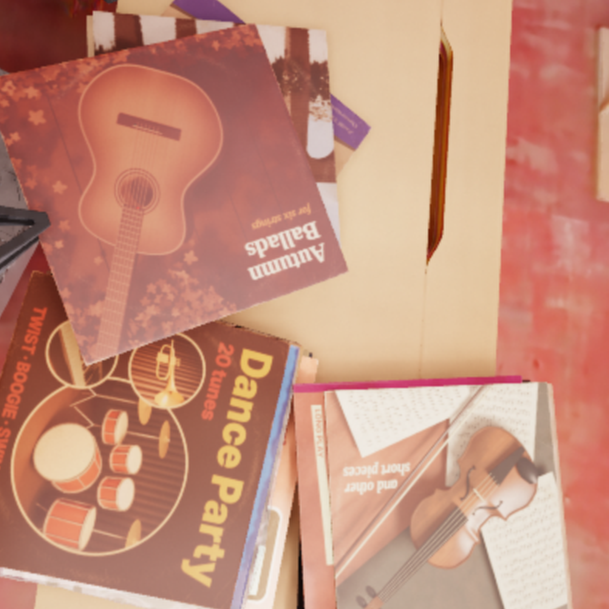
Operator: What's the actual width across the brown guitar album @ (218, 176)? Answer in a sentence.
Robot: The width across the brown guitar album @ (218, 176) works out to 29.8 centimeters.
